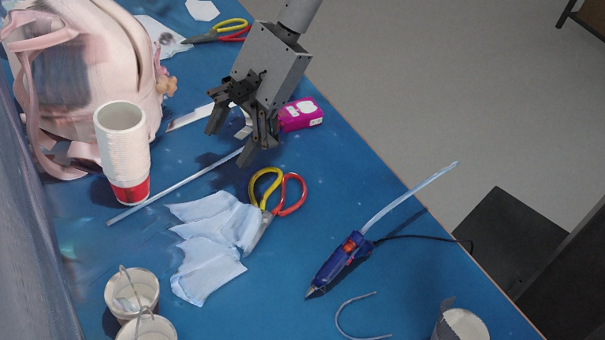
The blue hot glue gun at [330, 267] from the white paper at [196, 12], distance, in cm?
about 83.9 centimetres
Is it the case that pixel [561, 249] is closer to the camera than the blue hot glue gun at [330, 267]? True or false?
false
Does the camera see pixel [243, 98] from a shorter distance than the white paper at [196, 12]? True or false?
true
